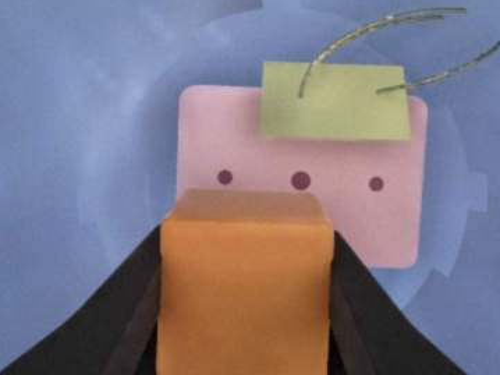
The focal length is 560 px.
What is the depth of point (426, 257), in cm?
16.5
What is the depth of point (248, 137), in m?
0.140
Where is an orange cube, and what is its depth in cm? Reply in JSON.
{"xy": [216, 293], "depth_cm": 8.9}
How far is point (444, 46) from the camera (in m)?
0.147
